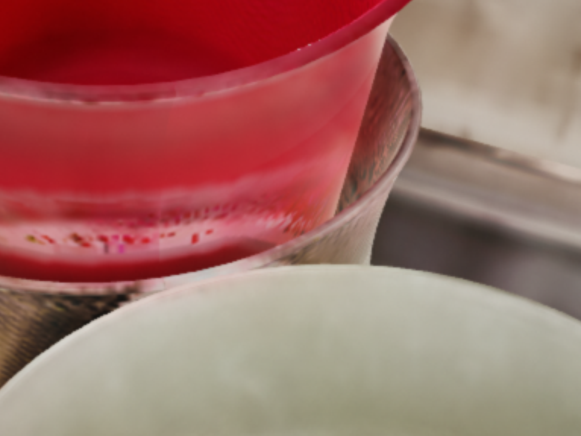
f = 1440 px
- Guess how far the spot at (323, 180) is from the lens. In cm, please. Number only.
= 19.3
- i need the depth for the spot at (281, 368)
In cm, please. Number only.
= 18.5
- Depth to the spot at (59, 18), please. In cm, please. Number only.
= 24.5
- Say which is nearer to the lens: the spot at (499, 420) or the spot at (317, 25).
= spot at (499, 420)
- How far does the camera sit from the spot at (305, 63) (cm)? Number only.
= 14.7
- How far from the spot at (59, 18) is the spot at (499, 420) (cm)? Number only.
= 10.8
